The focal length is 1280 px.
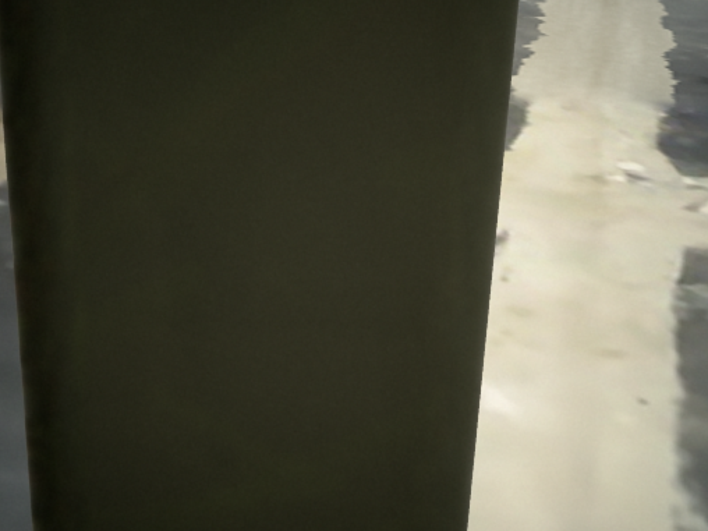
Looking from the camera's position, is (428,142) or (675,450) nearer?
(428,142)

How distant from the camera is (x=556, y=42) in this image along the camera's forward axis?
48.77 inches

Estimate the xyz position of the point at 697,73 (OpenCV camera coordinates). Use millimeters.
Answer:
(311, -174, 1170)

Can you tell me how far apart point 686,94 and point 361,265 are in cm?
111.0

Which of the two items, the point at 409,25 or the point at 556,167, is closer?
the point at 409,25

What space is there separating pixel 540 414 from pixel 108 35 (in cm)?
58.9

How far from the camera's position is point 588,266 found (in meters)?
0.775

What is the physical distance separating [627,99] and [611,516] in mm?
604

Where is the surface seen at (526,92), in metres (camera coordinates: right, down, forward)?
(0.145, -0.146, 1.087)

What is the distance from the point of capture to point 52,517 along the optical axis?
5.0cm

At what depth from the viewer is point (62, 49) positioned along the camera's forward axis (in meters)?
0.043

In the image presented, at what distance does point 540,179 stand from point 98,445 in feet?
2.853

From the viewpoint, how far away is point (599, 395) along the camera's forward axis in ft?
2.094

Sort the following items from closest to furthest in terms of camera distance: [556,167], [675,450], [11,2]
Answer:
[11,2] → [675,450] → [556,167]

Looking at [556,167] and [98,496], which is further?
[556,167]

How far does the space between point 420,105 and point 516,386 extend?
605 mm

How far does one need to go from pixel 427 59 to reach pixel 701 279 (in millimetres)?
753

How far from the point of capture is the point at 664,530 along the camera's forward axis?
0.540m

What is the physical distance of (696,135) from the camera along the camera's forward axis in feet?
3.311

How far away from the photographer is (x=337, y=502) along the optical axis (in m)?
0.051

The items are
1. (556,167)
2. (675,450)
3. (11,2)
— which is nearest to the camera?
(11,2)

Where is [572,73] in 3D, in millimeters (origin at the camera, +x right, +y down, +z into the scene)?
(194, -171, 1147)

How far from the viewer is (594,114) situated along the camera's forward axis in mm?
1043
